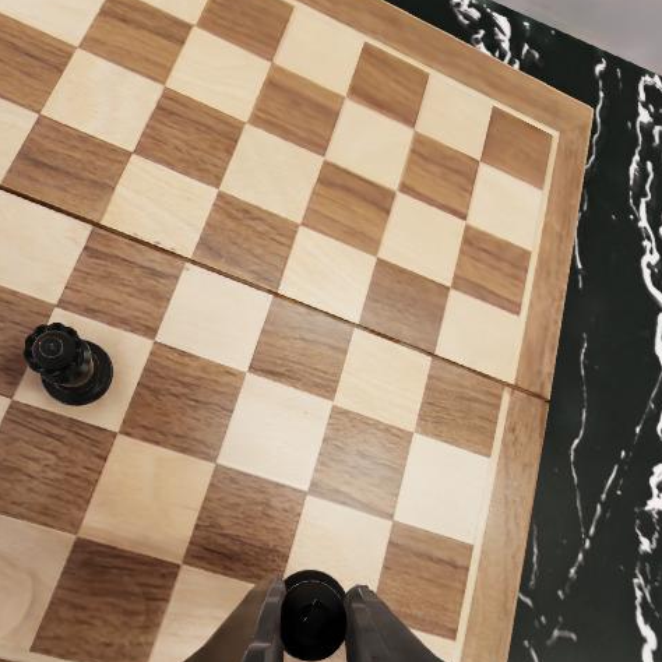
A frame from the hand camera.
Tell me the distance from the viewpoint to the black chessman located at column 73, row 358.
=> Looks like 11.6 centimeters.
Measure the black chessman located at column 73, row 358 to the spot at pixel column 122, row 447, straight line.
=> Roughly 4.2 centimeters.
Could you check which is nearer to the camera, the spot at pixel column 507, row 155 or the spot at pixel column 122, row 447?
=> Going with the spot at pixel column 122, row 447.
Looking from the camera, how much further away is the spot at pixel column 78, row 119 than the spot at pixel column 32, row 500?
=> Approximately 3.0 centimeters.
Along the viewing direction, how far away is the spot at pixel column 401, row 48?
=> I'd say 21.8 centimeters.
From the camera's point of view, is the spot at pixel column 24, row 295 or the spot at pixel column 566, row 604 farther away?
=> The spot at pixel column 566, row 604.
